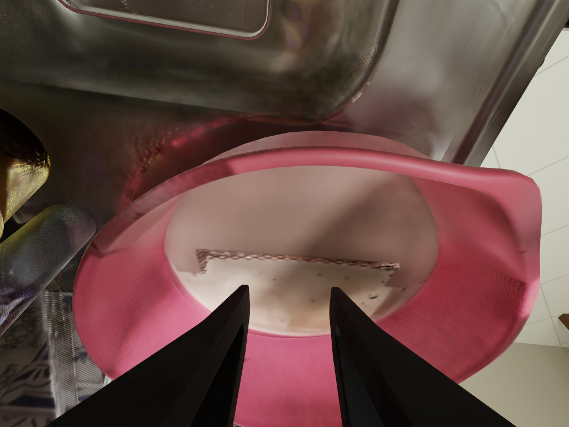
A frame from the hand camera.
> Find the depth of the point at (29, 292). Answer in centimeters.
23.8
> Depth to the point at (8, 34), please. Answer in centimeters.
25.5
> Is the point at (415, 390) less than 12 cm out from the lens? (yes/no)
yes
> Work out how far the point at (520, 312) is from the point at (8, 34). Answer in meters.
0.491
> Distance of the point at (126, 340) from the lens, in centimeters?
22.8
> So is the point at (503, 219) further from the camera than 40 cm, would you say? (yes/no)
no
